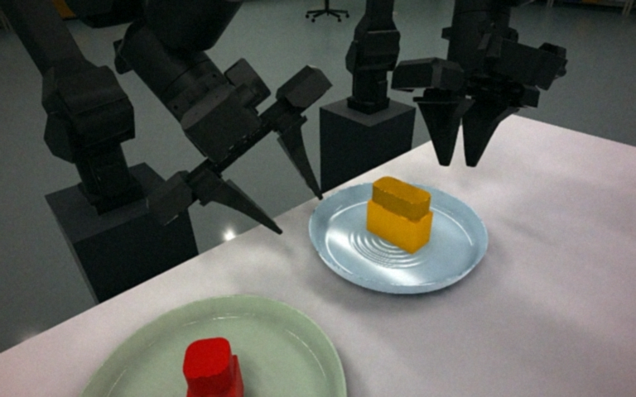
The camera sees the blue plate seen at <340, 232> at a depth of 44 centimetres.
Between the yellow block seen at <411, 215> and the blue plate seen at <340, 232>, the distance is 9 centimetres.
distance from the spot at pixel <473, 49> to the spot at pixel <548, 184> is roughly 23 centimetres
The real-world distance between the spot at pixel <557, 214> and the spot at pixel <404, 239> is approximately 21 centimetres.
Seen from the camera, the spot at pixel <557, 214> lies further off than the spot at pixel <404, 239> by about 6 centimetres.
